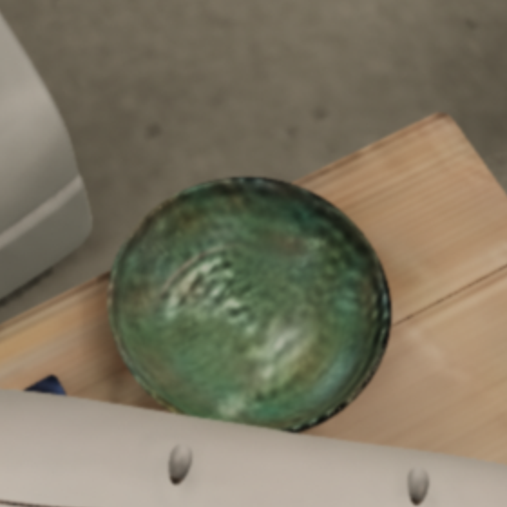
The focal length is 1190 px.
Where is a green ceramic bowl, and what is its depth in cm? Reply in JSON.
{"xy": [203, 328], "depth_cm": 89.2}
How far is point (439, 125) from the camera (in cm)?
97.1
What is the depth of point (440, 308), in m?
0.917
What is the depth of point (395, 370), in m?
0.898
